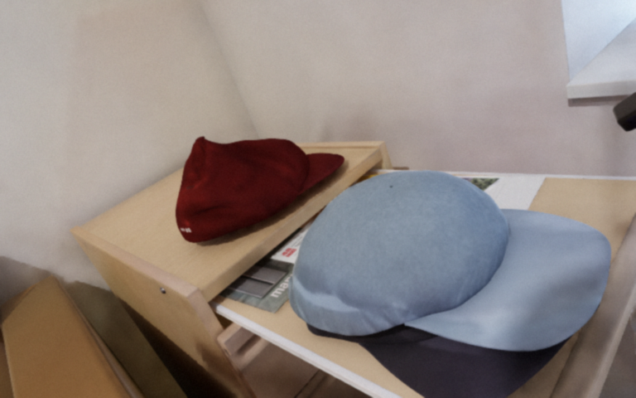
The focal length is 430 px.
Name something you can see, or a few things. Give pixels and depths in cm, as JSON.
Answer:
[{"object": "dark red cap", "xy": [264, 181], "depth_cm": 56.0}]

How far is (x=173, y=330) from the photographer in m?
0.67

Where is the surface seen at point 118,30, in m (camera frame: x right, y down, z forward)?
(-0.427, -0.361, 0.912)

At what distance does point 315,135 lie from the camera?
971 mm

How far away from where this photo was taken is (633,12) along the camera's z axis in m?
0.65

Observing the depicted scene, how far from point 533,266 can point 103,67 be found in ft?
2.98

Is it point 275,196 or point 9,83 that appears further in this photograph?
point 9,83

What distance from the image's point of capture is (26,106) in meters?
0.82

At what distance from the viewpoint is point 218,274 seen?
0.51 metres

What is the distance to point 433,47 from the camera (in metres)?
0.64

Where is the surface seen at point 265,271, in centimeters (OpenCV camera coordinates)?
(-6.7, 9.3, 54.6)

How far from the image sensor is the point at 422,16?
0.63 meters

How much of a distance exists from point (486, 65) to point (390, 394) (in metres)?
0.47

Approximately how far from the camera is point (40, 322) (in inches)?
26.08

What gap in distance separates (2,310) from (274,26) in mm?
742

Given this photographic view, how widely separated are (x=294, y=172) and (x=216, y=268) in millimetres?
164

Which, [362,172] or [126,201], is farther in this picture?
[126,201]
